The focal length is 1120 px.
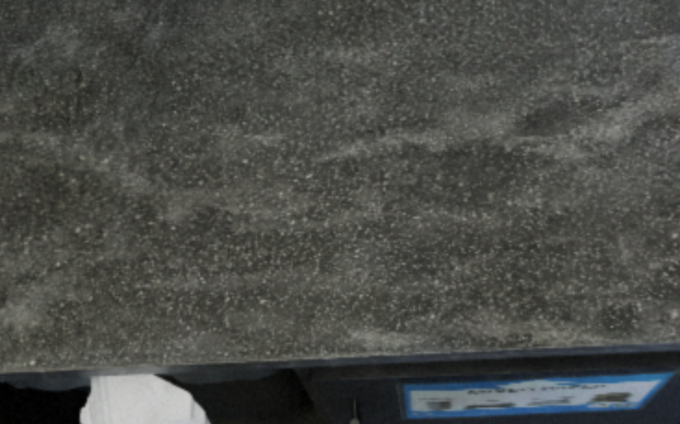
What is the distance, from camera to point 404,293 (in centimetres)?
102.2

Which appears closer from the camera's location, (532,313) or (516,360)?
(532,313)

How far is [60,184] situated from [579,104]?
505 millimetres

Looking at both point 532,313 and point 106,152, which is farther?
point 106,152

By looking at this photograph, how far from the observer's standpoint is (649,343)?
39.03 inches

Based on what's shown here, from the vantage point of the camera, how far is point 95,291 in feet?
3.428

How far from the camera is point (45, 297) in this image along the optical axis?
1.047 m

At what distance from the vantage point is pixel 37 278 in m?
1.053

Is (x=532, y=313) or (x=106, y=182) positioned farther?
(x=106, y=182)

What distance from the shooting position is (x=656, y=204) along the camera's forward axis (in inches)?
40.62

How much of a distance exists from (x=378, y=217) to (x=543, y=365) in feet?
0.859

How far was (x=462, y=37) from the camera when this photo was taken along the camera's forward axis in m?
1.102

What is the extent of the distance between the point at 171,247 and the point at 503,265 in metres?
0.308

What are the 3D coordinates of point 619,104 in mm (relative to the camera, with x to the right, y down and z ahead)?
(263, -101, 1067)

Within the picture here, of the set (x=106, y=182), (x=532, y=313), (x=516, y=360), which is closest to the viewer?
(x=532, y=313)

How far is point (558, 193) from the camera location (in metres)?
1.042

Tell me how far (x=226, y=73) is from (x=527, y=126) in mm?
298

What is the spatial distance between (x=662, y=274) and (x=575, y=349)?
4.03 inches

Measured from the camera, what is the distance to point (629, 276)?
101.2 cm

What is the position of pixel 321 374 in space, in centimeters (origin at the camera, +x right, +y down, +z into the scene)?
(-2.0, 17.2, 118.5)

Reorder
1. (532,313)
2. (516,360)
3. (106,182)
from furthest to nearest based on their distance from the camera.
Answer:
(516,360) > (106,182) > (532,313)

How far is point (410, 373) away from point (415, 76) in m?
0.312

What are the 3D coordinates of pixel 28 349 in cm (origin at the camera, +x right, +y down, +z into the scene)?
(-28.9, 12.7, 103.1)
